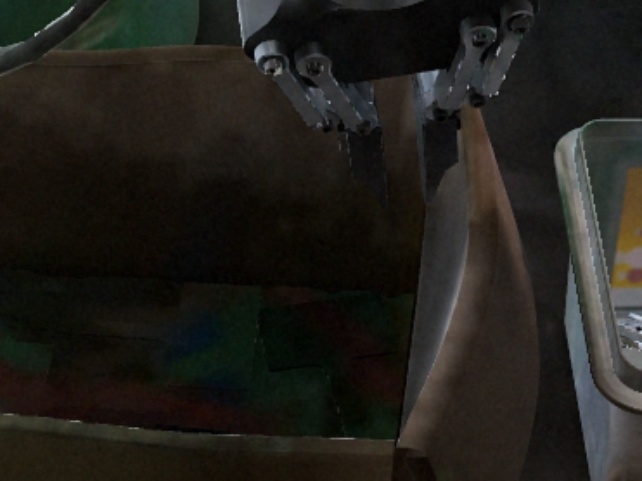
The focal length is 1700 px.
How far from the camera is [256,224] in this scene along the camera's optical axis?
0.806 m

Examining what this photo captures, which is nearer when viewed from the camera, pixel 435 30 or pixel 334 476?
pixel 435 30

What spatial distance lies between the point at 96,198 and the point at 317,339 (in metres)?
0.124

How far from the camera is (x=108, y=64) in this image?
74.1 cm

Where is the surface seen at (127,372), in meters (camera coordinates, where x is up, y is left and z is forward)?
(-0.062, 0.091, 0.796)

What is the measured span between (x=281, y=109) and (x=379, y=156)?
18.1 cm

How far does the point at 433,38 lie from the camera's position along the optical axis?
531 mm

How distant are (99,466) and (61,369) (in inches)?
7.57

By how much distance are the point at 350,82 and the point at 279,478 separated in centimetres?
15.2

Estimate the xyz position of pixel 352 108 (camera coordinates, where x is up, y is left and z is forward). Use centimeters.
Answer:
(4.3, -1.0, 54.4)

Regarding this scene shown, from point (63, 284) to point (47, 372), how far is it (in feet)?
0.193

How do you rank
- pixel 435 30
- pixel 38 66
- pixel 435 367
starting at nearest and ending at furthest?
pixel 435 30, pixel 435 367, pixel 38 66

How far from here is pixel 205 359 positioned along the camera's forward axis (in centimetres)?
79.4

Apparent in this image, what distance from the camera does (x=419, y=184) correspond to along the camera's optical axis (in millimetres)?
785

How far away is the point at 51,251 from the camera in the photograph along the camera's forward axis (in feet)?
2.711

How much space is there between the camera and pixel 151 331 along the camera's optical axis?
80.5cm

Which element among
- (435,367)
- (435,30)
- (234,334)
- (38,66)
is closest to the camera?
(435,30)

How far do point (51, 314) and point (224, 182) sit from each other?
10.9cm

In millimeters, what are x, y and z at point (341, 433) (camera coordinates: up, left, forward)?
(-88, -9, 774)

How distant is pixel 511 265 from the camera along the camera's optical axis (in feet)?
2.282

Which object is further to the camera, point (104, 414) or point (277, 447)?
point (104, 414)

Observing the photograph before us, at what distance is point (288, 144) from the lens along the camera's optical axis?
771mm
